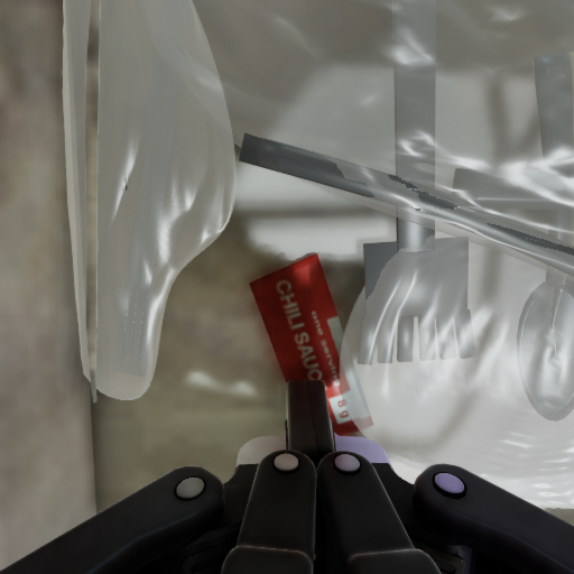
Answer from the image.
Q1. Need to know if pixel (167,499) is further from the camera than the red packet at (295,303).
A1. No.

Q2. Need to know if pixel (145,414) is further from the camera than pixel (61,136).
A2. Yes.

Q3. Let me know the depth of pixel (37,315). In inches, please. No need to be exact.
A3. 4 inches.

